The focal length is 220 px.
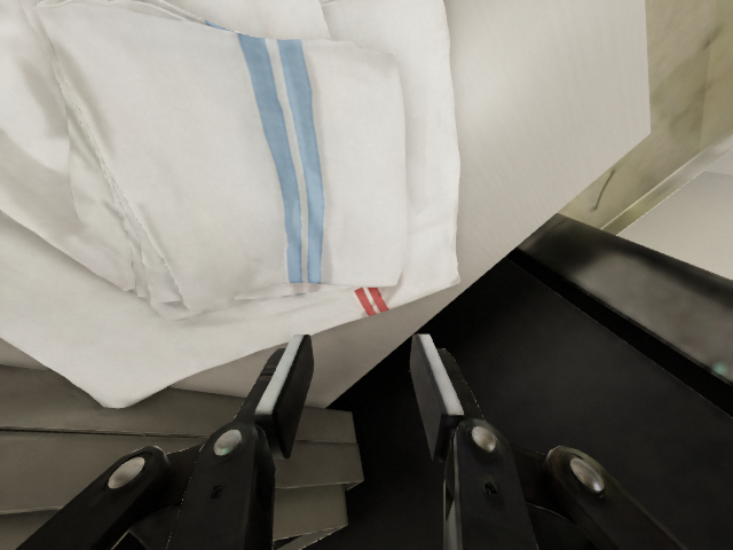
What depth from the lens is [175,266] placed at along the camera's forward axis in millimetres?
124

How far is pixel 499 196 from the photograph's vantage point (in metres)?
0.189

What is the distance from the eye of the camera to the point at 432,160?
140mm

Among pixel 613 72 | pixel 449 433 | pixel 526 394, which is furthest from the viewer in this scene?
pixel 526 394

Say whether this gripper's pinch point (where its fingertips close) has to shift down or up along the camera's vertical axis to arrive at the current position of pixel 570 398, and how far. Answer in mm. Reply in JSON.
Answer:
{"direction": "down", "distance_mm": 81}

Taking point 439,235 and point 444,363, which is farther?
point 439,235

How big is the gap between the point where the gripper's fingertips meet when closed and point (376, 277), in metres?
0.082

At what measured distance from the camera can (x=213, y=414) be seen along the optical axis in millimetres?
238

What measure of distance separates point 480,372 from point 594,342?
0.112 m

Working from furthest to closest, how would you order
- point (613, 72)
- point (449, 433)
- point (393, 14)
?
point (613, 72) > point (393, 14) > point (449, 433)

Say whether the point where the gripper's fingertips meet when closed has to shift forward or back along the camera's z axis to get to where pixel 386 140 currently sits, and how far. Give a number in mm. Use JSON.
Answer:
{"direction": "forward", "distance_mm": 19}

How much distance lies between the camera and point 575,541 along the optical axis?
4.4 centimetres

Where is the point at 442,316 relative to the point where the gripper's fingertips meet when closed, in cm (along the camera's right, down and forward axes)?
(12.1, 3.2, 23.8)

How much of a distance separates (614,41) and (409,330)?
0.278 metres

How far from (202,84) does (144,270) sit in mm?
109

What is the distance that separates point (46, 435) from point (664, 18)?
2109 mm

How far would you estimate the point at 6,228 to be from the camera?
119 mm

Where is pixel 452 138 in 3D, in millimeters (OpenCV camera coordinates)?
(54, -85, 134)

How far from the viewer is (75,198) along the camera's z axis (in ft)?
0.351

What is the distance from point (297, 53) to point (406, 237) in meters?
0.112

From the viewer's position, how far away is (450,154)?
139mm

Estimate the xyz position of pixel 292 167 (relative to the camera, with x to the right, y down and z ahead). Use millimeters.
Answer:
(-38, -55, 112)

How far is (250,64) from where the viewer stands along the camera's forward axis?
0.280ft

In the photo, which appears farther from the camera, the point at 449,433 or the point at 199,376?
the point at 199,376

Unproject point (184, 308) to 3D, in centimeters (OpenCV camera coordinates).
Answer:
(-13.1, 2.4, 15.6)

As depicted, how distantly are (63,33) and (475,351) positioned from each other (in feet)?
1.195

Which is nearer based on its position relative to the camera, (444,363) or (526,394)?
(444,363)
